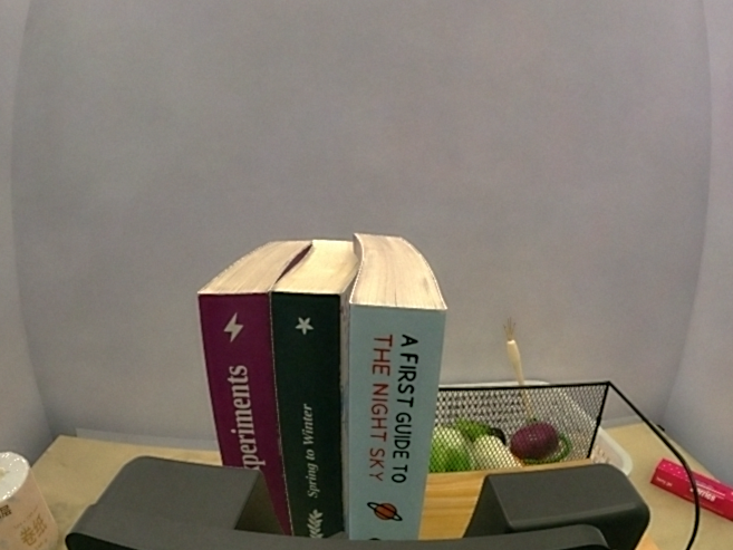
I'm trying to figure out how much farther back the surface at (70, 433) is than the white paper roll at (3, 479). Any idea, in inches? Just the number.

10.9

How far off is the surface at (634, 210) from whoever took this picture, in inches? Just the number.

23.4

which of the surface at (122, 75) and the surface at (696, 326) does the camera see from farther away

surface at (696, 326)

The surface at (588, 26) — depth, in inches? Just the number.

20.6

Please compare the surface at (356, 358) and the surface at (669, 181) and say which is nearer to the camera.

surface at (356, 358)

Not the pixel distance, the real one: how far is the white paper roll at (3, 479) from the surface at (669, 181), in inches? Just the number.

41.4

